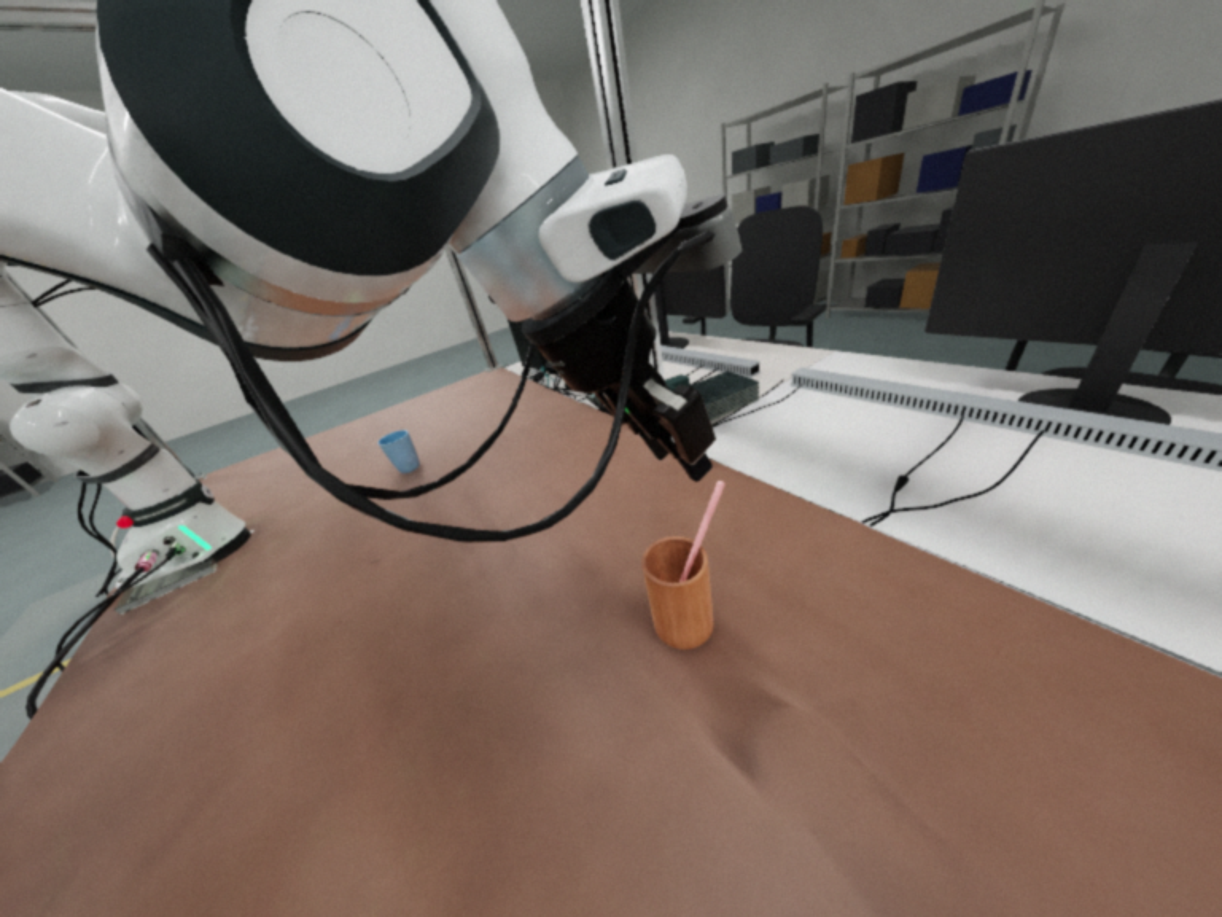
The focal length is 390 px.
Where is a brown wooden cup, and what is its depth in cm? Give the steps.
Position in the image: (661, 559)
Edges: (671, 536), (685, 649)
Size in pixels = √((685 - 671)² + (649 - 536)²) = 114 px
Real size ≈ 14.6 cm
Depth = focal length × real size / size in pixels = 390 × 14.6 / 114 = 49.9 cm
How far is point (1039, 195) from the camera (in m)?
0.696
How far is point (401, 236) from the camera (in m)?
0.133
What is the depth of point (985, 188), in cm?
74.3
